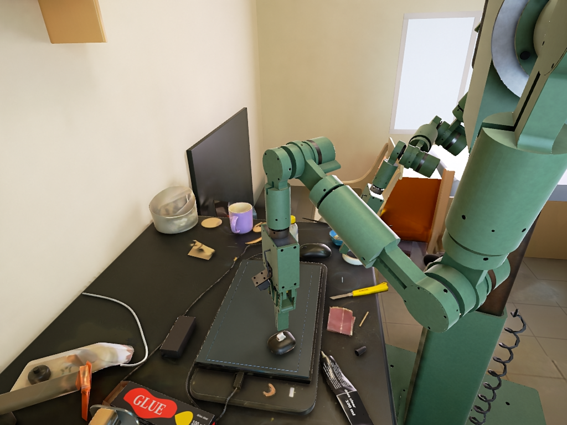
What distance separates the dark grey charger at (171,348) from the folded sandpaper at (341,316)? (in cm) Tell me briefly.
40.0 centimeters or so.
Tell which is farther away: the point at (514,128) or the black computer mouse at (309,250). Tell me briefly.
the black computer mouse at (309,250)
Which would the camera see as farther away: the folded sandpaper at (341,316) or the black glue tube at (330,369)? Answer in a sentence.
The farther one is the folded sandpaper.
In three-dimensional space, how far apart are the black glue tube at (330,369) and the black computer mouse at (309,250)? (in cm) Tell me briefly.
About 43.9 centimeters, straight-line.
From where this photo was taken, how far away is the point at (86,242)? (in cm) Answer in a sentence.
The point at (86,242) sits about 100.7 centimeters away.
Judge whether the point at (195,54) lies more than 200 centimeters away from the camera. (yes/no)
no
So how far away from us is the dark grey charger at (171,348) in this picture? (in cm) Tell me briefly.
About 75.4 centimeters from the camera.
